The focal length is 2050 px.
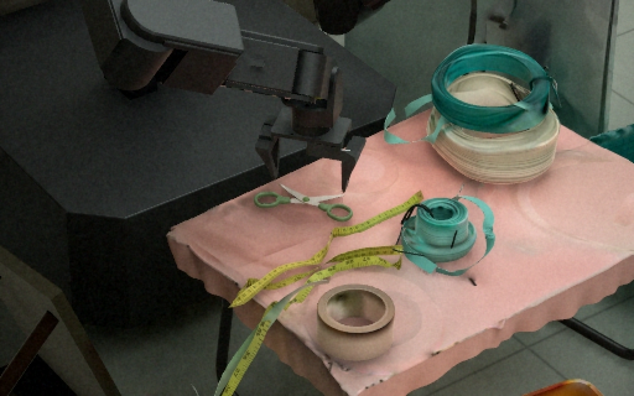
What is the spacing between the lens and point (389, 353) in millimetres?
2657

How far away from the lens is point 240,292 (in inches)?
108.26

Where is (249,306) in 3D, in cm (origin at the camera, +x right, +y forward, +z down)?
(-9.1, 276.3, 14.6)

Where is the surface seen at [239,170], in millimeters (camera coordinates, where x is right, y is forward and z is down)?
(-116, 3067, -42)

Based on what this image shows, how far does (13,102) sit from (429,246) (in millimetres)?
777

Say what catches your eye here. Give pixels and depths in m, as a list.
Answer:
- green handled scissors (299, 196): 2.925 m
- large teal strip coil (456, 63): 3.035 m
- small turquoise strip roll (426, 232): 2.799 m
- brown tape roll (344, 297): 2.691 m
- yellow measuring tape (259, 285): 2.745 m

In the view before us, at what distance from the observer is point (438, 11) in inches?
131.15

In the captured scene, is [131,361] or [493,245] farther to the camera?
[131,361]

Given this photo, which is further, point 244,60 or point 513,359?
point 513,359

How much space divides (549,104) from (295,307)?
0.533 m

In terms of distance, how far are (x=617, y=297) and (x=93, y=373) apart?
987 mm

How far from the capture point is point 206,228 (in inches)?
112.95

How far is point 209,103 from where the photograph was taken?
3.213 m

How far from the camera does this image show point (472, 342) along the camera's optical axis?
2.695 meters

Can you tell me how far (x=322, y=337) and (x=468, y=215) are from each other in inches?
14.26

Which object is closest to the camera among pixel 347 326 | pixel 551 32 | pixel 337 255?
pixel 347 326

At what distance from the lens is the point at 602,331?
3.170 meters

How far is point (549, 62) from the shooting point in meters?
3.320
